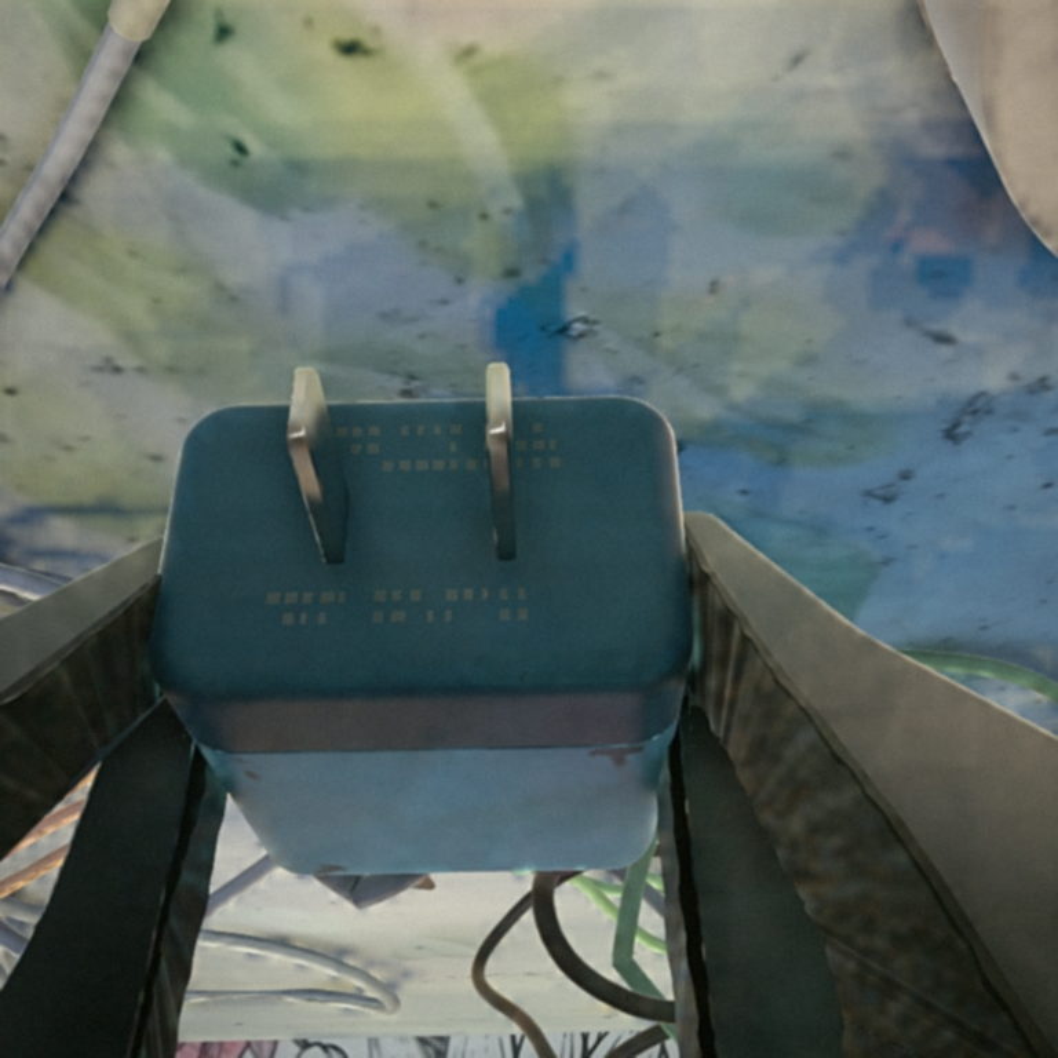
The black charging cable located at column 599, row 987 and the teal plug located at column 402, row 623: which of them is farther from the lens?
That would be the black charging cable.
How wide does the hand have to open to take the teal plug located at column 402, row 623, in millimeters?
Somewhere near 39 mm.
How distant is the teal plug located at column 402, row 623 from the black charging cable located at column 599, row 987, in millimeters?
Estimated: 103 mm.
